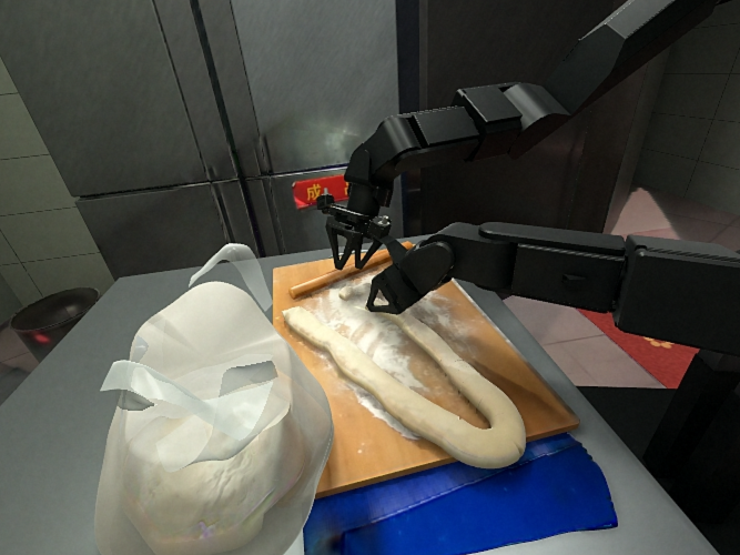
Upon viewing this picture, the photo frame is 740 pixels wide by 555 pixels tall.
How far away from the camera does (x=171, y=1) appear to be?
39.99 inches

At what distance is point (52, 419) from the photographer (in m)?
0.48

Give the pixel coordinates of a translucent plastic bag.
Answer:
(188, 448)

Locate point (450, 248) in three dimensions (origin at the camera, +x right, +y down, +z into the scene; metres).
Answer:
(0.101, -0.038, 0.447)

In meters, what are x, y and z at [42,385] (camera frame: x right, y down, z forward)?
(-0.504, 0.166, 0.537)

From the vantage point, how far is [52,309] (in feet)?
5.57

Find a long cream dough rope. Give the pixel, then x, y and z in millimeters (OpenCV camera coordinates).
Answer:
(416, 419), at (51, 154, 393)

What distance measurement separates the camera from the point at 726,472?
700 mm

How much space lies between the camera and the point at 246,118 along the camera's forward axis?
46.83 inches

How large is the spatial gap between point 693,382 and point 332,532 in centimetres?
80.7

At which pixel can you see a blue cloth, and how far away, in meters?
[454, 493], 0.358 meters

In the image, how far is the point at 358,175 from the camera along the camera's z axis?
0.57m

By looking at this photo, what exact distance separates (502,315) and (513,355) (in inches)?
4.42

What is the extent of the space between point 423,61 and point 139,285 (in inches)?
42.06

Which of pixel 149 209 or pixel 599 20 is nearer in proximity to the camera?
pixel 149 209

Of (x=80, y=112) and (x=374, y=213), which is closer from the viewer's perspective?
(x=374, y=213)

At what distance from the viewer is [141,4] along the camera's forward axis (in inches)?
39.69

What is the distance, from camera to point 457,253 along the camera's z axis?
450mm

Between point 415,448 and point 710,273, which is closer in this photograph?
point 710,273

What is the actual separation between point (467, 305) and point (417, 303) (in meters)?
0.08
